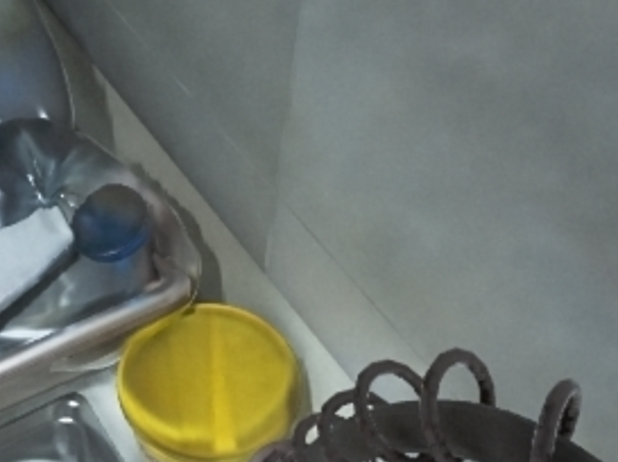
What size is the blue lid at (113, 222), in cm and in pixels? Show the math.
Physical size ≈ 5.8 cm
Opposite edges: (81, 254), (140, 196)
Apparent size = √((140 - 81)² + (254 - 196)²) = 83 px
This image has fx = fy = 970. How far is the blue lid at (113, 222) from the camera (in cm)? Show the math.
Depth = focal length × physical size / apparent size = 970 × 5.8 / 83 = 67.8 cm
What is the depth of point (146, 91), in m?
0.76
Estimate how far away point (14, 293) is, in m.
0.63
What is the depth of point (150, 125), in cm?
78.3
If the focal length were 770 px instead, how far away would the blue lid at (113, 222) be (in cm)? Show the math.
Depth = focal length × physical size / apparent size = 770 × 5.8 / 83 = 53.8 cm
